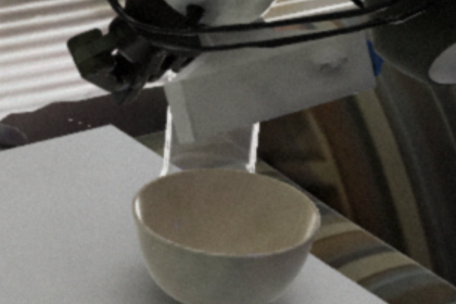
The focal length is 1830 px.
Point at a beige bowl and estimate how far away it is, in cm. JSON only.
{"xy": [245, 225], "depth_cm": 152.2}
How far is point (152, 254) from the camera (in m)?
1.424
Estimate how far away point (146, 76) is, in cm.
120.8
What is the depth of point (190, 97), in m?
1.059
